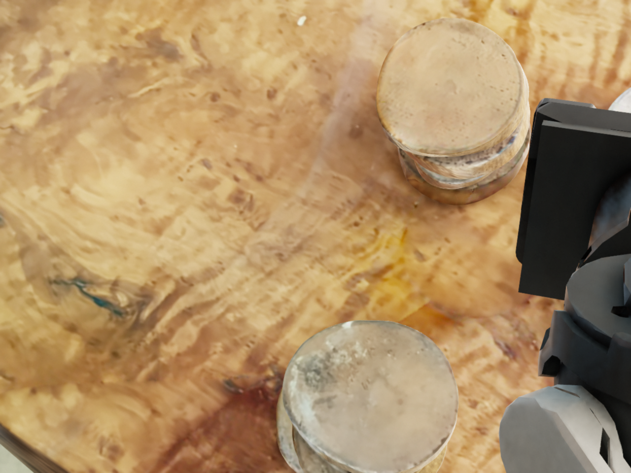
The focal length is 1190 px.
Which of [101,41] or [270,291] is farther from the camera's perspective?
[101,41]

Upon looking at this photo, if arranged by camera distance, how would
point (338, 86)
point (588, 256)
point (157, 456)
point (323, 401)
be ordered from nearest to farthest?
point (588, 256) → point (323, 401) → point (157, 456) → point (338, 86)

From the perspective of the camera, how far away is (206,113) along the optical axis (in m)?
0.68

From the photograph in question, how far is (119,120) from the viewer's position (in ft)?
2.27

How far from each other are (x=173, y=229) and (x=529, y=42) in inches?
8.84

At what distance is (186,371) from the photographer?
2.109 ft

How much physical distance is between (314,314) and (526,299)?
113mm

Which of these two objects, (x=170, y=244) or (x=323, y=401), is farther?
(x=170, y=244)

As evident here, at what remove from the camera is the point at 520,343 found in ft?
2.02

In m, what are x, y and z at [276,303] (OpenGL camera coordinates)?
(-0.021, -0.037, -0.645)

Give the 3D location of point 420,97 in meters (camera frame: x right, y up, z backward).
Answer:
(0.052, 0.068, -0.582)

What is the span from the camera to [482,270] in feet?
2.06

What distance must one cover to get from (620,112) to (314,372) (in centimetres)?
19.4

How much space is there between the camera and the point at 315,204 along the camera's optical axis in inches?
25.85

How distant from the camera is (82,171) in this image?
2.256ft

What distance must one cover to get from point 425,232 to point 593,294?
34.5 cm

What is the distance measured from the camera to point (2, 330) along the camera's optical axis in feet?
2.19

